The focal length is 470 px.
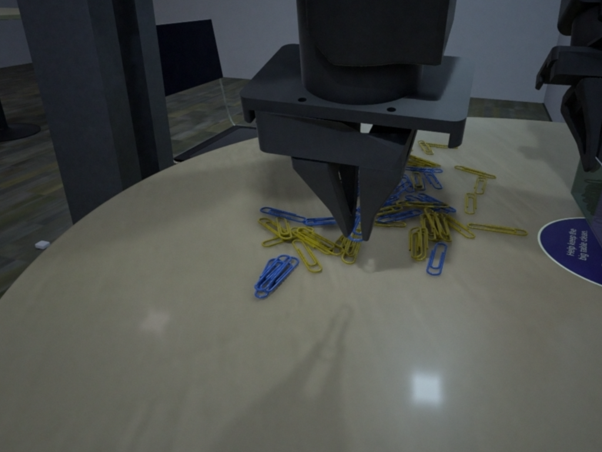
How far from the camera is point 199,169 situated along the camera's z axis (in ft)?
1.742

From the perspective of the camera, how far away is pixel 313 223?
0.407 m

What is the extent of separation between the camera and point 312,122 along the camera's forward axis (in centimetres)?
21.2

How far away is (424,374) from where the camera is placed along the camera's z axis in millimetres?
252

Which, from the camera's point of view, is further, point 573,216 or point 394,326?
point 573,216

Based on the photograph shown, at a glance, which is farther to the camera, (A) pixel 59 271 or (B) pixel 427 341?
(A) pixel 59 271

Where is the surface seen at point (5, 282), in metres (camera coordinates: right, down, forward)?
(-1.021, 0.195, 1.673)

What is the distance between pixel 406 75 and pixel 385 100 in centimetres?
1.4

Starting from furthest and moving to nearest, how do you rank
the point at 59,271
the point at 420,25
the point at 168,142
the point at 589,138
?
the point at 168,142 → the point at 589,138 → the point at 59,271 → the point at 420,25

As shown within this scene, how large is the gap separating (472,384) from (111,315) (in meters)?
0.218

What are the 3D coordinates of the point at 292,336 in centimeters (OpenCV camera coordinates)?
(-0.5, 6.6, 28.0)

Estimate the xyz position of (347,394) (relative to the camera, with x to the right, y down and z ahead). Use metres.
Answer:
(0.024, 0.087, 0.240)

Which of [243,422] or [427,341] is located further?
[427,341]

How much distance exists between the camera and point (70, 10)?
1.560 ft

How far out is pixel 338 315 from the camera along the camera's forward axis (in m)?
0.298

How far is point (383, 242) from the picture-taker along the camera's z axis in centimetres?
38.2

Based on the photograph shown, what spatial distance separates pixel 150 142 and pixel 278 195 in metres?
0.252

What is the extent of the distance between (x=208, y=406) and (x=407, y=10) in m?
0.199

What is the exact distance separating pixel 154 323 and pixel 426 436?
0.170 m

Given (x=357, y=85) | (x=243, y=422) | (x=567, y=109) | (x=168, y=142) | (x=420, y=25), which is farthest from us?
(x=168, y=142)

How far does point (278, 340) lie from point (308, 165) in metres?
0.111

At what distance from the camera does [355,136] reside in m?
0.211

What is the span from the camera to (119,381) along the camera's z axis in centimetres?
25.0
